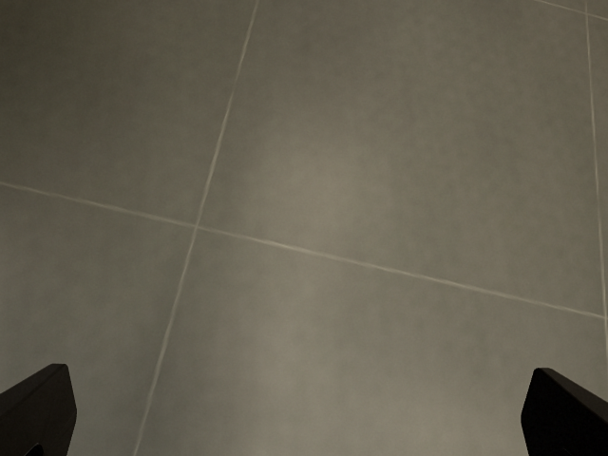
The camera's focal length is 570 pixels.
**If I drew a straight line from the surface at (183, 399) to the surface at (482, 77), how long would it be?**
around 695 millimeters

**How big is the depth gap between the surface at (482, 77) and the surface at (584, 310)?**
around 142 millimeters

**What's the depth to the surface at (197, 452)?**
around 655 millimeters

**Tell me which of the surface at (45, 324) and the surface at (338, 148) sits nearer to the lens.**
the surface at (45, 324)

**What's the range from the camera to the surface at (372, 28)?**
around 960 millimeters

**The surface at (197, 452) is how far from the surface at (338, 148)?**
around 459 millimeters

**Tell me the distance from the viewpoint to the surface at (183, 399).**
around 675 millimeters

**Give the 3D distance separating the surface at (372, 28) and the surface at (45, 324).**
around 678 millimeters

